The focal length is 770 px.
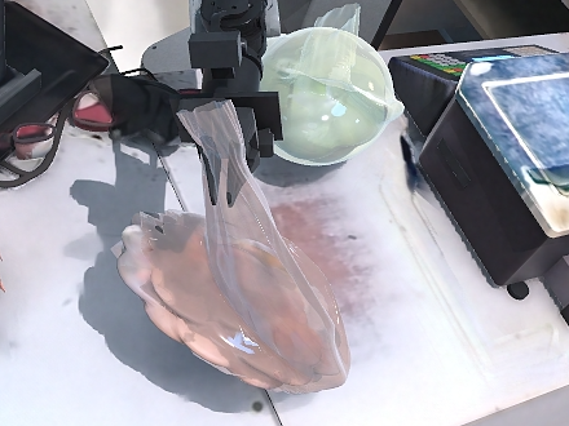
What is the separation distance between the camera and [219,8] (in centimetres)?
77.4

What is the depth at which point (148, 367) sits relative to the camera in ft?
2.824

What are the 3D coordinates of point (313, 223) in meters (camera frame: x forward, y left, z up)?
(1.057, -0.040, -0.015)

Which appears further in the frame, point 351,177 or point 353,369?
point 351,177

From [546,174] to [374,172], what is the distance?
250mm

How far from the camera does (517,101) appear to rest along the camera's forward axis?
3.579 ft

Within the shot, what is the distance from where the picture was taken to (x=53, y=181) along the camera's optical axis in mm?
977

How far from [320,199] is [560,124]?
1.151 feet

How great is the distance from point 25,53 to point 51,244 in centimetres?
30.4

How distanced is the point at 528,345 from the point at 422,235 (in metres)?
0.207

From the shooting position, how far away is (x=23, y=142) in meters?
0.952

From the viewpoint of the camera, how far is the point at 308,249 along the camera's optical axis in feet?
3.371

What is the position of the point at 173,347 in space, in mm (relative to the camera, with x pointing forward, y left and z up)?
(884, 128, -156)

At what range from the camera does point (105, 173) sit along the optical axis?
100.8 cm

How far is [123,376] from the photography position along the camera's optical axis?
84.6cm

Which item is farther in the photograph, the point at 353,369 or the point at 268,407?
the point at 353,369

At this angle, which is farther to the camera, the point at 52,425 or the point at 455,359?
the point at 455,359
